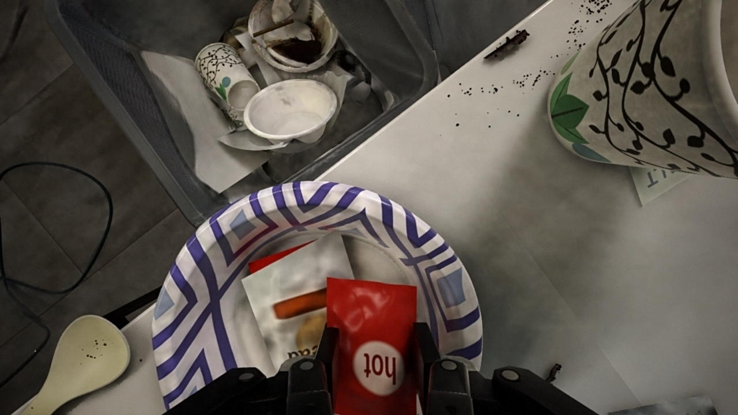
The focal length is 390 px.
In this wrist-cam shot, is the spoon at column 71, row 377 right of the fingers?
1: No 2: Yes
1
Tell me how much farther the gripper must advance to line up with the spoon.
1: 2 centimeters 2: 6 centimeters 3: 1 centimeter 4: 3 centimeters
4
